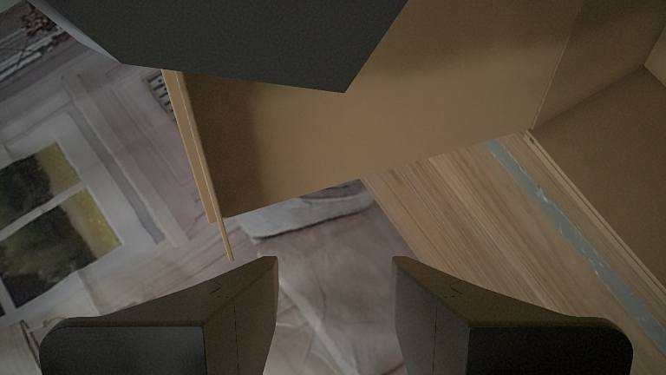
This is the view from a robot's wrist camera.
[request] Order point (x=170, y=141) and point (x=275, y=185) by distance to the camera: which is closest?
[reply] point (x=275, y=185)
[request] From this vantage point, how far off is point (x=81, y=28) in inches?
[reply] 1.8
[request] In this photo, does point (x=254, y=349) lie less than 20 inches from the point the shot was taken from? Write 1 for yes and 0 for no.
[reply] 1
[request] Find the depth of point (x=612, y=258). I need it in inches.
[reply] 17.4
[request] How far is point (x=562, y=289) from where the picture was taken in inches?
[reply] 20.2
